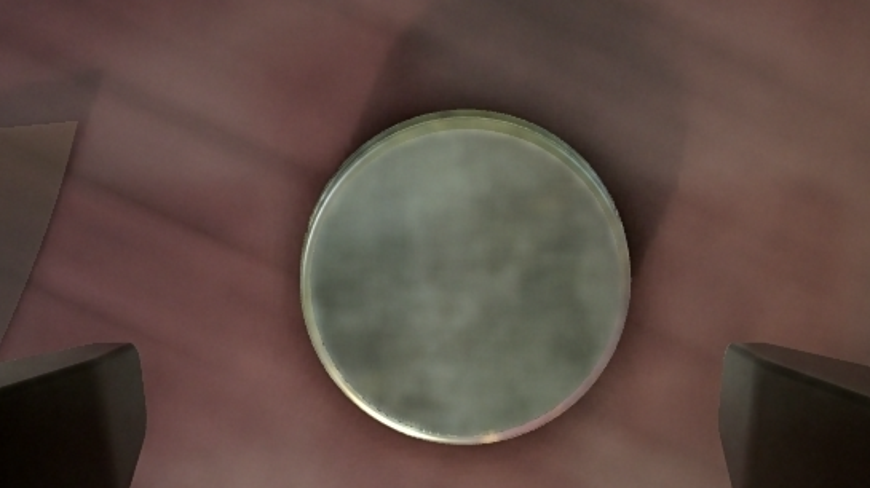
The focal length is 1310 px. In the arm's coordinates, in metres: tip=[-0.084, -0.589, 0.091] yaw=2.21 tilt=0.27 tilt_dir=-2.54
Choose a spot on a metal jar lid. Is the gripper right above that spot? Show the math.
Metal jar lid: at (516, 233)
Going straight down, the gripper lands at: (435, 322)
Error right in the image: about 0.010 m
Error up in the image: about 0.012 m
Image right, in the arm's axes = (cos(yaw), sin(yaw)) = (cos(2.21), sin(2.21)) = (-0.597, 0.803)
Image up, in the arm's axes = (-sin(yaw), cos(yaw)) = (-0.803, -0.597)
Move = error right * image right + error up * image up = 0.010 * (-0.597, 0.803) + 0.012 * (-0.803, -0.597) = (-0.016, 0.001) m
New position = tip + move = (-0.084, -0.589) + (-0.016, 0.001) = (-0.100, -0.588) m
Length of the move = sqrt((-0.016)^2 + 0.001^2) = 0.016 m
Lined up (within 0.02 m)? 0.016 < 0.02, so yes
